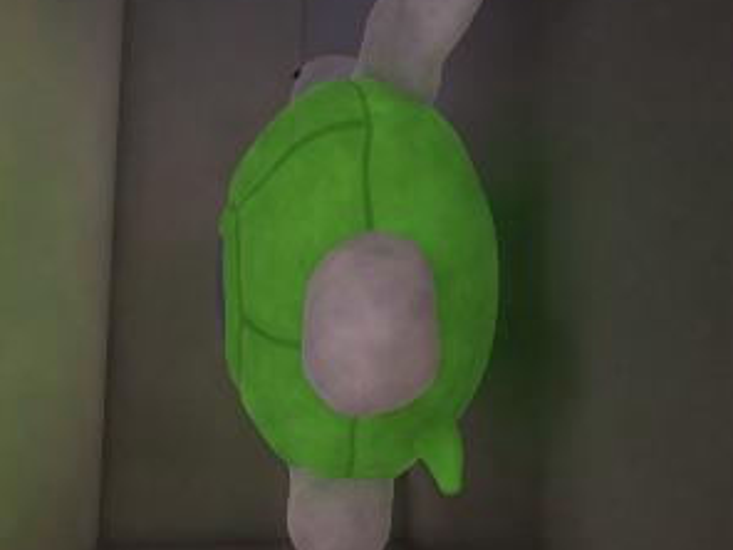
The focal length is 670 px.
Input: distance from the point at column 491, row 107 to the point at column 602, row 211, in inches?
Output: About 4.2 in
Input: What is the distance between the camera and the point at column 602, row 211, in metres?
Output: About 0.179 m
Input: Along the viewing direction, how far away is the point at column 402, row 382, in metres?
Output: About 0.171 m
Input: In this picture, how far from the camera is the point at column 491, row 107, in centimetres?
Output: About 27.2 cm
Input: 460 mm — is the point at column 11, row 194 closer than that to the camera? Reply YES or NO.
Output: YES
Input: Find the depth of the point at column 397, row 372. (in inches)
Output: About 6.7 in
